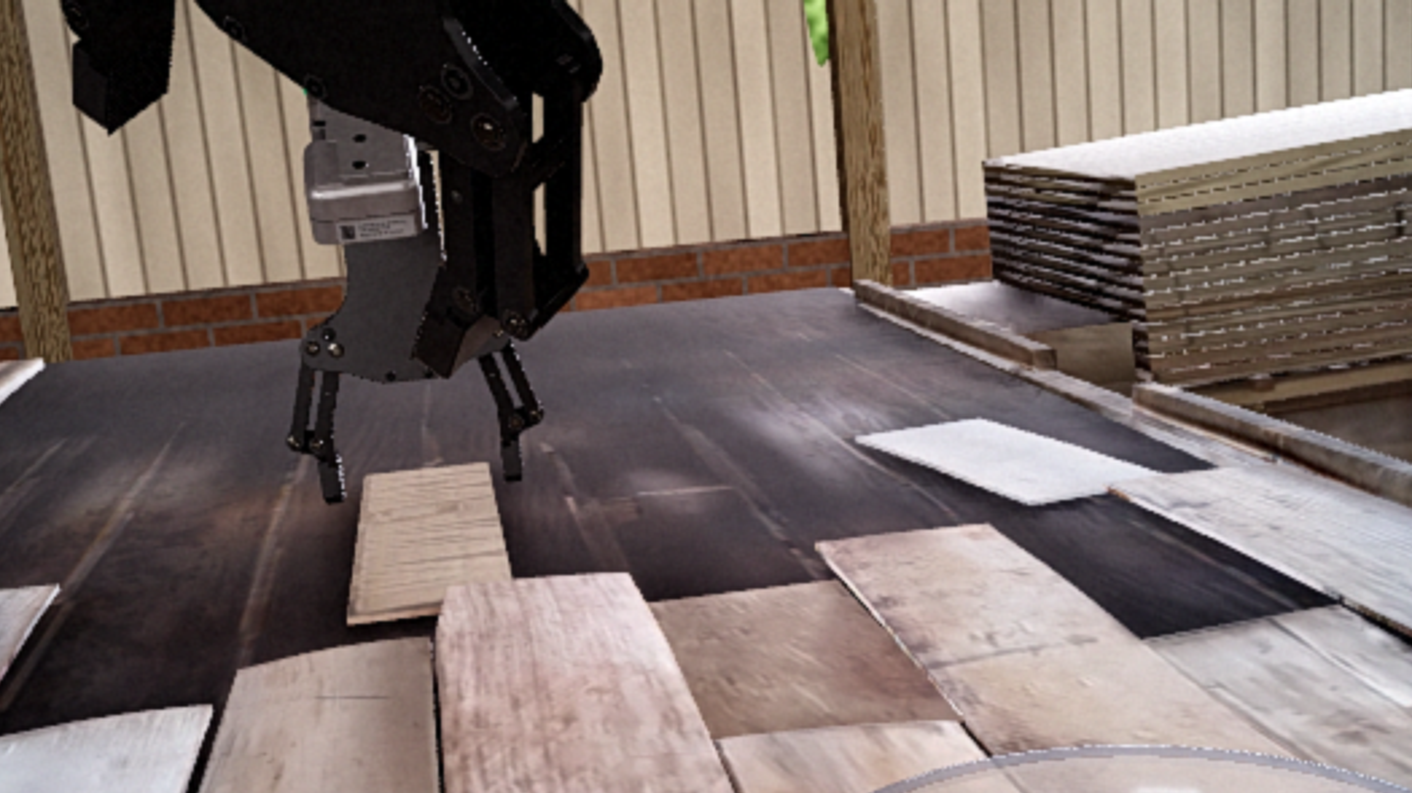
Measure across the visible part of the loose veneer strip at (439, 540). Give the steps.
Physical span: about 6.4 cm
Opposite edges: (355, 550), (502, 533)
Span in the image = sqrt((502 - 355)^2 + (550 - 533)^2) = 148 px
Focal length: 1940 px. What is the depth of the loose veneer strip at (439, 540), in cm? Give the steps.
Distance from the camera = focal length * physical span / span in the image = 1940 * 6.4 / 148 = 83.9 cm
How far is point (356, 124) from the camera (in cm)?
73.8
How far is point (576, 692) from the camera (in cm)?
58.3
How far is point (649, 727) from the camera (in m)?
0.56
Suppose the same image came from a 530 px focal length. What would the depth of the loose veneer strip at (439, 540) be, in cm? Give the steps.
Distance from the camera = focal length * physical span / span in the image = 530 * 6.4 / 148 = 22.9 cm
